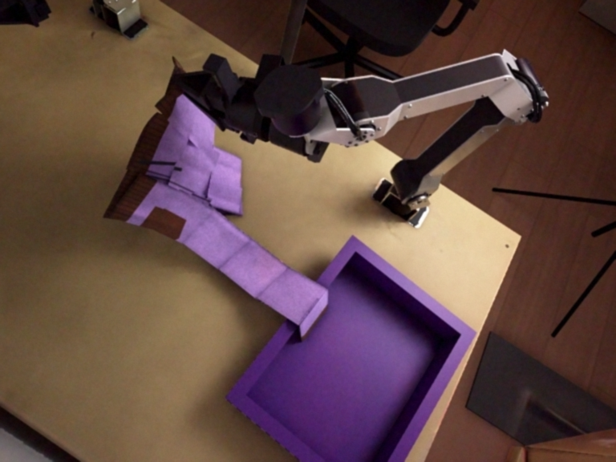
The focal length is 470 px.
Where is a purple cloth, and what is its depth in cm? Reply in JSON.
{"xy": [176, 174], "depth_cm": 69.9}
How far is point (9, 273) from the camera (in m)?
0.768
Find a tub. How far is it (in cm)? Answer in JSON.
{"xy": [380, 326], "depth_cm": 86.1}
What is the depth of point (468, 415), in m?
1.629
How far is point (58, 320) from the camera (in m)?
0.758
